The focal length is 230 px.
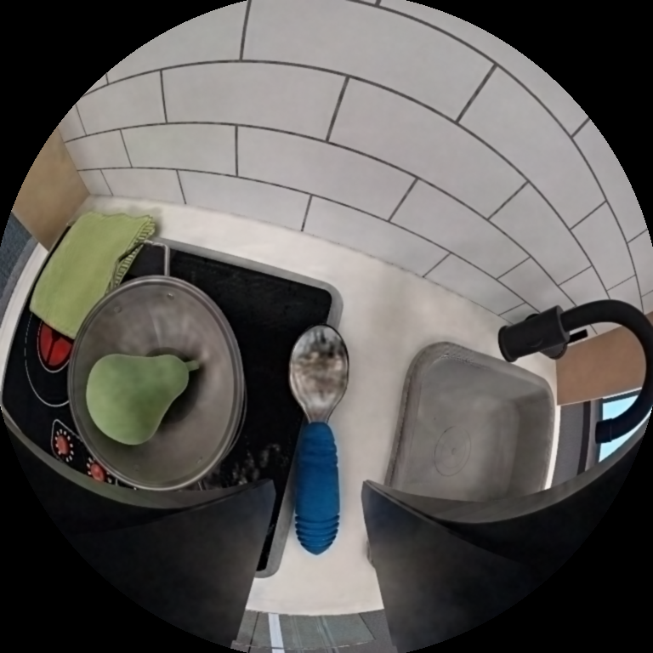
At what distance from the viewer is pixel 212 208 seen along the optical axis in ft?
0.468

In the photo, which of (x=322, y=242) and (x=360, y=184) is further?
(x=322, y=242)

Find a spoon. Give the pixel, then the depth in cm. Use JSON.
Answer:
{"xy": [323, 354], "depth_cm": 12.0}

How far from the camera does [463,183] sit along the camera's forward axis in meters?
0.087

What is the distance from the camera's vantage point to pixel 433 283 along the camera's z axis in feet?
0.552

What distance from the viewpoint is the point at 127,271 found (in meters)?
0.109

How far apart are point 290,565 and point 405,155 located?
0.752ft

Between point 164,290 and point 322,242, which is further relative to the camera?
point 322,242

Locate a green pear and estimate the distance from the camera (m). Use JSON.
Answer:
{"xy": [122, 412], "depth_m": 0.057}

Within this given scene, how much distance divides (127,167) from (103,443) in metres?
0.186

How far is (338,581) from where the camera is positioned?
0.083m

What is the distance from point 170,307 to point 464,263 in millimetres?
183

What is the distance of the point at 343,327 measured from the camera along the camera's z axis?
0.450ft

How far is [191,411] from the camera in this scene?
0.318ft

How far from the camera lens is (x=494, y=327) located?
0.572 feet

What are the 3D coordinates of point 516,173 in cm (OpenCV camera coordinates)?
(9.2, -7.4, 6.7)

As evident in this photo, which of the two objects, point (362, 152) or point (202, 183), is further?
point (202, 183)

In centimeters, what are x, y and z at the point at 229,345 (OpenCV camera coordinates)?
(-3.8, 0.7, 8.5)

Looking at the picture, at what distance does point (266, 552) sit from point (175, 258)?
0.183 meters
